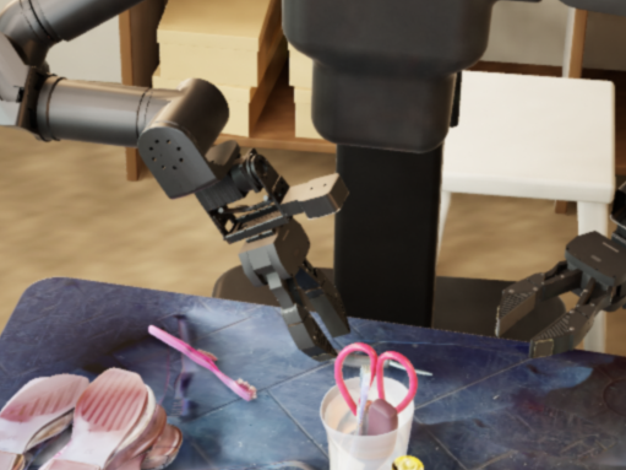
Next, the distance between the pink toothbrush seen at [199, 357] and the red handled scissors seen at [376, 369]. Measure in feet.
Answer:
Approximately 1.0 ft.
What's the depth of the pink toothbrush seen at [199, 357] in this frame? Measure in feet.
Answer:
Approximately 8.7 ft.
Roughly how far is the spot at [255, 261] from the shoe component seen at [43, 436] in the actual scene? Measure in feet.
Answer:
Approximately 1.1 ft.
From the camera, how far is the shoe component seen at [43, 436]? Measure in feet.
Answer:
Approximately 8.2 ft.
